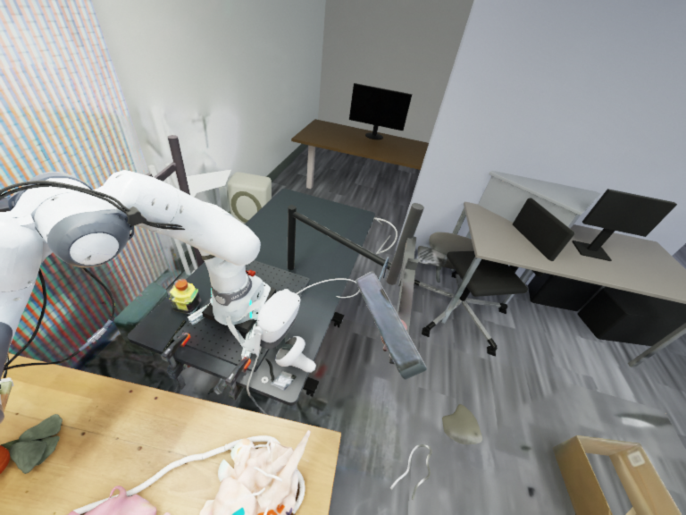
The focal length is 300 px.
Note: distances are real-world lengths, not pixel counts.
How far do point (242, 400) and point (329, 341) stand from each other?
65.5 centimetres

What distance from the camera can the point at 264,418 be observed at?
2.909 feet

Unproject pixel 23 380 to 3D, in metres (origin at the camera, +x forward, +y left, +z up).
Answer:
(0.881, 0.935, -0.360)

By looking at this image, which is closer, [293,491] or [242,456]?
[293,491]

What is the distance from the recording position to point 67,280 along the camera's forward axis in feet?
4.842

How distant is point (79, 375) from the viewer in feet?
2.986

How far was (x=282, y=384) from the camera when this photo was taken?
36.96 inches

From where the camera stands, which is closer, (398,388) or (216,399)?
(216,399)

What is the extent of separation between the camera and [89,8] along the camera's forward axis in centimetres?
130.0

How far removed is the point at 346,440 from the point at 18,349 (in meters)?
1.601

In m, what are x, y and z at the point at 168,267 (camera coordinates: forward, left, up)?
(2.197, 1.276, -0.075)

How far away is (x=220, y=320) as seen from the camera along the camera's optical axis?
3.300ft

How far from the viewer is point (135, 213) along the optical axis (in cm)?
56.0

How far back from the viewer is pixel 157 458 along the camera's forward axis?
78.3 cm

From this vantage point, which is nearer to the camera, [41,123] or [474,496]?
[41,123]

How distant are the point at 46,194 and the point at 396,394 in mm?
1877

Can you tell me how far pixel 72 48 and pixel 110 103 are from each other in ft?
0.811

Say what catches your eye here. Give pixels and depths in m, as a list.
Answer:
- emergency stop button [184,299]: 1.046 m
- thick white rope [171,467]: 0.763 m
- peach cloth [276,464]: 0.716 m
- vegetable plushie [34,451]: 0.734 m
- controller [293,355]: 0.866 m
